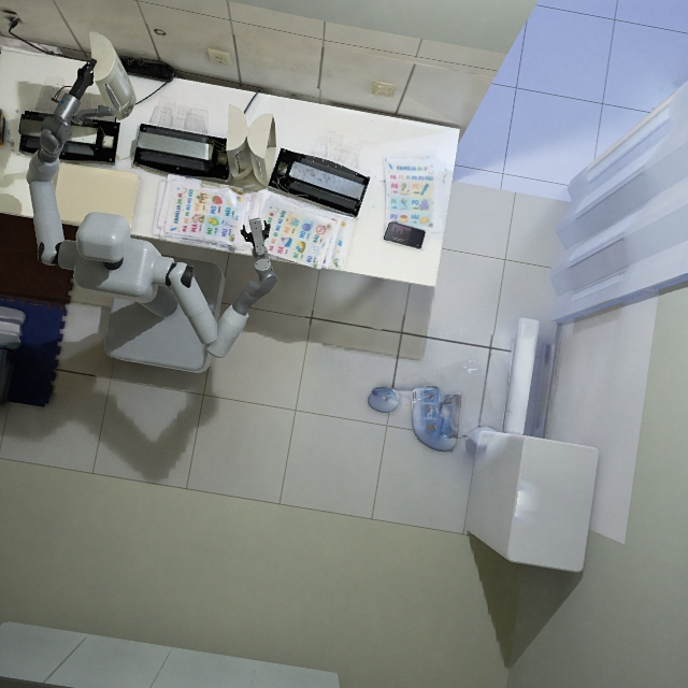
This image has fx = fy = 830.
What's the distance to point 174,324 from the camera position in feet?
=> 12.6 ft
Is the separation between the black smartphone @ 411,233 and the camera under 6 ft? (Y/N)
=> N
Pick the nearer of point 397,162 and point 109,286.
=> point 109,286
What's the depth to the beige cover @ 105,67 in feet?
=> 8.8 ft
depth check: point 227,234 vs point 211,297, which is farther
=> point 211,297
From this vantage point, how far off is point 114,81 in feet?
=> 9.1 ft
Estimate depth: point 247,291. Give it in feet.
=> 9.5 ft
